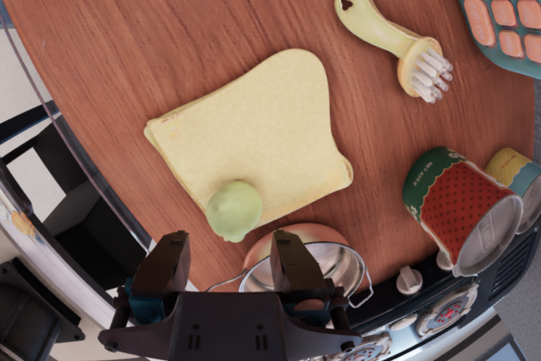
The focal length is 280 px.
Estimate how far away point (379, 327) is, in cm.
20.7
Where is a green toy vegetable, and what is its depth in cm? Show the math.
Location: (241, 208)
Edges: (215, 231), (254, 188)
Span in the image = sqrt((254 - 215)^2 + (231 - 188)^2) = 58 px
Physical span ≈ 3.5 cm
Depth = focal length * physical span / span in the image = 280 * 3.5 / 58 = 16.9 cm
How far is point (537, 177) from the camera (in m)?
0.132
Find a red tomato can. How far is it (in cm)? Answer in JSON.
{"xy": [458, 227], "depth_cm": 12.8}
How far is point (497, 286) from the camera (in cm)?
21.2
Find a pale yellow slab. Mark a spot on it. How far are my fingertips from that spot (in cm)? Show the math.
Where the fingertips would meet: pixel (230, 243), depth ≈ 14.5 cm
Pale yellow slab: pixel (242, 117), depth ≈ 16.3 cm
Ahead = object depth - fingertip depth = 16.3 - 14.5 = 1.8 cm
Right of the fingertips ≈ 0.7 cm
Down from the fingertips ≈ -7.0 cm
Distance = sqrt(ahead^2 + right^2 + down^2) = sqrt(1.8^2 + 0.7^2 + (-7.0)^2) = 7.3 cm
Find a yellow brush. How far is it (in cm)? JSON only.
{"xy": [360, 21], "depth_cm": 13.8}
